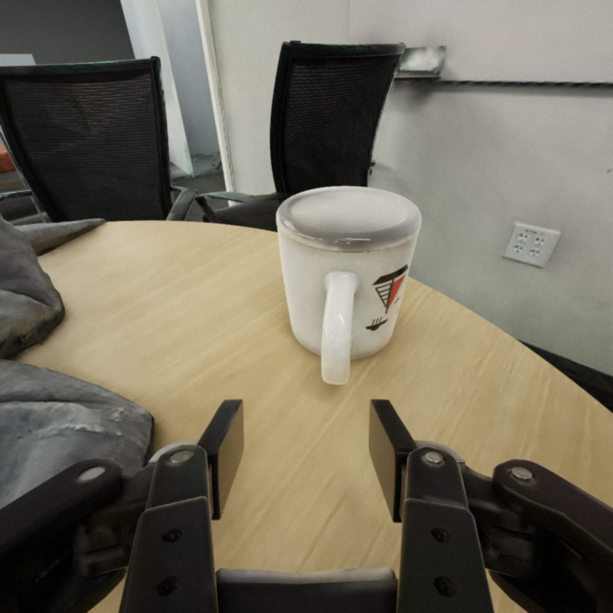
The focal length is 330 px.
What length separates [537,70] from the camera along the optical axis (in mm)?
818

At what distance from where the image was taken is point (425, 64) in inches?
37.82

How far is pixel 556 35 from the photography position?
771 millimetres

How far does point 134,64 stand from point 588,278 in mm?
1397

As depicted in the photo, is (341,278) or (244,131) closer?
(341,278)

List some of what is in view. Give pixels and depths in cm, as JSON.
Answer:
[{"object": "white mug", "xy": [358, 241], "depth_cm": 18.7}]

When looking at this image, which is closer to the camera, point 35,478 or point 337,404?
point 35,478

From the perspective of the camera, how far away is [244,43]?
1345 mm

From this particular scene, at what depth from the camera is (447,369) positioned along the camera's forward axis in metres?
0.244

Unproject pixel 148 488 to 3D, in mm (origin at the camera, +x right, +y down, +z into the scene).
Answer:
(-37, 43, 78)

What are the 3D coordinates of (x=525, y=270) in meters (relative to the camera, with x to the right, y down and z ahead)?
(0.712, -0.116, 1.074)

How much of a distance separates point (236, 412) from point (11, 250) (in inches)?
11.92

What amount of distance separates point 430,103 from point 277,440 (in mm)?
1159

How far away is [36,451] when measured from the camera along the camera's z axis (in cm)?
16.2

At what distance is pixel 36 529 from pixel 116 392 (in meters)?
0.192

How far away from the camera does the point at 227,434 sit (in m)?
0.100

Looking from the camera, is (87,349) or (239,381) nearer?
(239,381)

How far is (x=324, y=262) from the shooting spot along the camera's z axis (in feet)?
0.652
